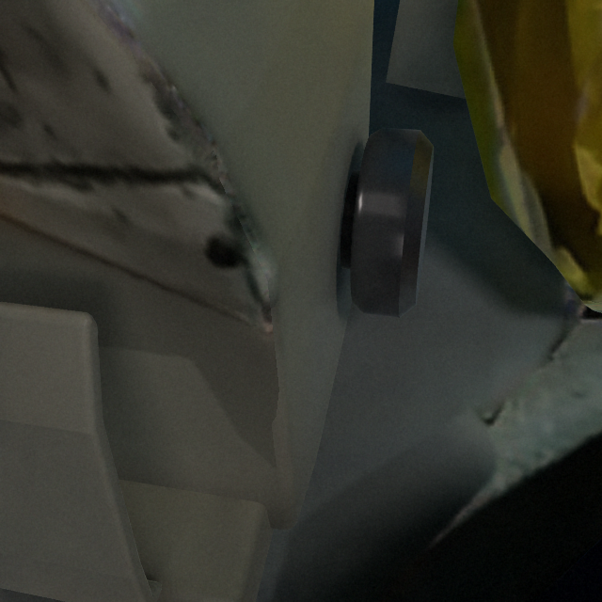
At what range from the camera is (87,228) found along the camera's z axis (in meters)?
0.118

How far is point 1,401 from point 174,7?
7.1 centimetres

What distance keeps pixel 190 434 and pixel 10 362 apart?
51mm

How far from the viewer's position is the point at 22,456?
127mm

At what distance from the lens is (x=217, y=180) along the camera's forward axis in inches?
4.14

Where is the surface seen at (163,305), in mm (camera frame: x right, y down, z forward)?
(-25, 1, 128)

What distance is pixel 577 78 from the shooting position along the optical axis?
194mm

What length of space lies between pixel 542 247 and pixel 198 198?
0.456 feet

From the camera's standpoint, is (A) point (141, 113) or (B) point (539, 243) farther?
(B) point (539, 243)

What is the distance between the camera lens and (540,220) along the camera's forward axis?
0.212 meters

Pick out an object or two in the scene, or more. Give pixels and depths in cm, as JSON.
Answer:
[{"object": "sewing machine handwheel", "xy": [401, 165], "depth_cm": 17.5}]

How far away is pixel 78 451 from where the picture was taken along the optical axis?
123 mm

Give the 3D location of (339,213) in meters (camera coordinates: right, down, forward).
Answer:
(0.010, -0.022, 0.179)

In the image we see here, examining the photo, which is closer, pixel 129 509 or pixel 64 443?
pixel 64 443

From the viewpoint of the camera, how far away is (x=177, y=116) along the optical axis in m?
0.099

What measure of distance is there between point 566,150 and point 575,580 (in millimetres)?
118

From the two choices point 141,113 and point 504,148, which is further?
point 504,148

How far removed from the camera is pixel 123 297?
0.129 m
